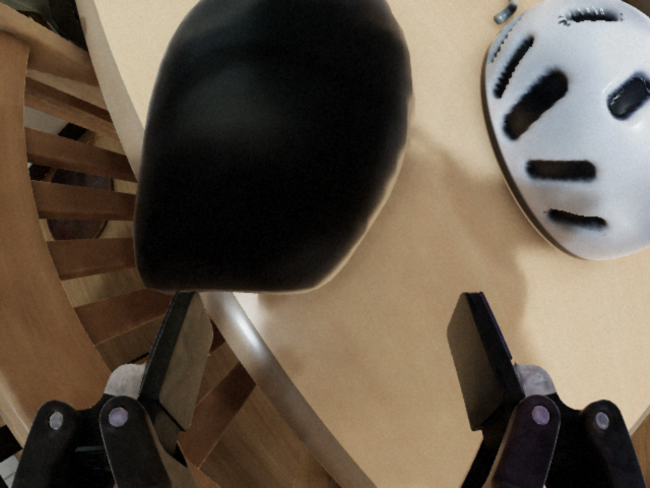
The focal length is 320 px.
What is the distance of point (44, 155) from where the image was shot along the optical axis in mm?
159

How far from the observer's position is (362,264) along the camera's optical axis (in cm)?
18.1

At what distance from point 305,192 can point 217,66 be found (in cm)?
5.8

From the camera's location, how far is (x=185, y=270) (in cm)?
10.3

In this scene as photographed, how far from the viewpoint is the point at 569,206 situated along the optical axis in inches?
5.58

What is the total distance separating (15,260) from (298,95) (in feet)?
0.531

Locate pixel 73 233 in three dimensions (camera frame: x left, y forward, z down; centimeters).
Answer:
(93.7, 93.3, -4.0)

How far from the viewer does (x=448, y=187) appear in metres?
0.182

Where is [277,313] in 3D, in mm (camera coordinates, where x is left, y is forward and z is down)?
(27, 180, 40)

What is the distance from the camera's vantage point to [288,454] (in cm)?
93.0

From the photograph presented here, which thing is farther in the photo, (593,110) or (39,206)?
(39,206)

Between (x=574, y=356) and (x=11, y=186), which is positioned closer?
(x=11, y=186)

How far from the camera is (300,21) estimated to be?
104 mm

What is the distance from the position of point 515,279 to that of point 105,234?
119.5cm

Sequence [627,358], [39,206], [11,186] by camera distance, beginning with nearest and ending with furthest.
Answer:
[11,186], [39,206], [627,358]

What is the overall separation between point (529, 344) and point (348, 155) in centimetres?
17.8

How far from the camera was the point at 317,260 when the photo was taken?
0.115 meters
